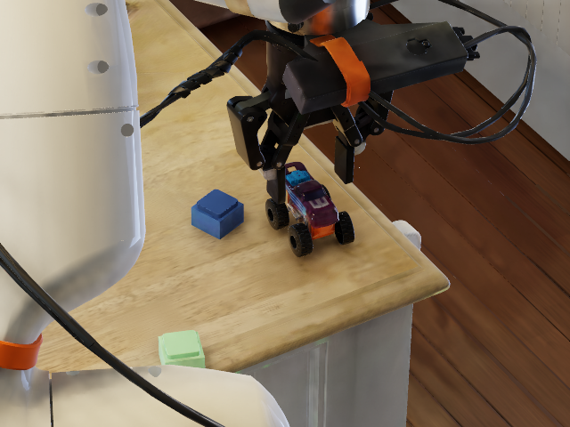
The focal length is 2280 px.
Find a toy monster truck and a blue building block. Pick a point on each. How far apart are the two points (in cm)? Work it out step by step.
Toy monster truck: pixel (318, 213), depth ~ 187.4 cm
Blue building block: pixel (229, 213), depth ~ 190.9 cm
Difference in the image plane ~ 7.4 cm
Depth difference = 190.9 - 187.4 = 3.5 cm
Total distance = sqrt(difference in the image plane**2 + depth difference**2) = sqrt(7.4**2 + 3.5**2) = 8.2 cm
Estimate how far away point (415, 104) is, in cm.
364.3
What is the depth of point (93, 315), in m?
1.834
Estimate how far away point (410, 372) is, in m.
3.140
